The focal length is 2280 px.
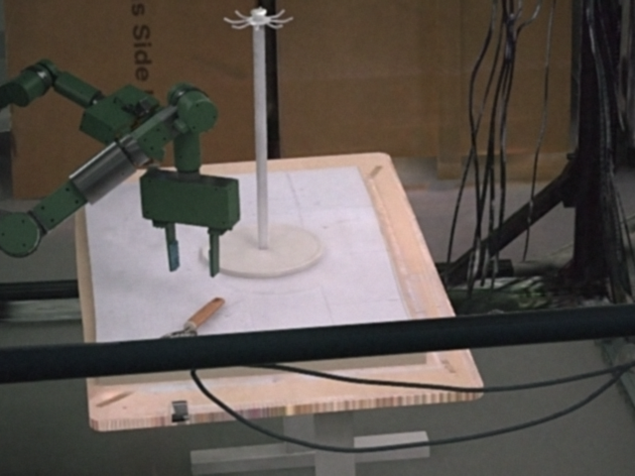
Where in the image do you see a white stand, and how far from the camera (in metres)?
(237, 249), 3.883 metres

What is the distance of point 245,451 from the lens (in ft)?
14.681

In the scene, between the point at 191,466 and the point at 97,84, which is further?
the point at 97,84

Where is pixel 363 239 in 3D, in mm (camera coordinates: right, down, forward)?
(80, 3, 3935)

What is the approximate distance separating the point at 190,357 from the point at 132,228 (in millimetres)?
1274

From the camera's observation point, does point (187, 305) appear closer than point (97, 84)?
Yes

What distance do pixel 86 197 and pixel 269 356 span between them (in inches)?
31.02

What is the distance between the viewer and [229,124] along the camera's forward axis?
574.9 cm

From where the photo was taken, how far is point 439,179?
228.10 inches

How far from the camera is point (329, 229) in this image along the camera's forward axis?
3979 mm

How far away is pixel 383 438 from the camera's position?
4.501m

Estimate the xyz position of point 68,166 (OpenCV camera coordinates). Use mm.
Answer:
(-625, -181, 5727)

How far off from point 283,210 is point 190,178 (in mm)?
510

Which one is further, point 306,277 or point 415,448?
point 415,448

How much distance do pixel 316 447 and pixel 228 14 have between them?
290.3cm

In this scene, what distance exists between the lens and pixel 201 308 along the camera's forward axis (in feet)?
11.987

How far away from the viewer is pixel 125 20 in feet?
18.353

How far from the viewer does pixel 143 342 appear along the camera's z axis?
2761 mm

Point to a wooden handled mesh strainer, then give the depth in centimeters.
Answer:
[206, 313], 364.2 centimeters
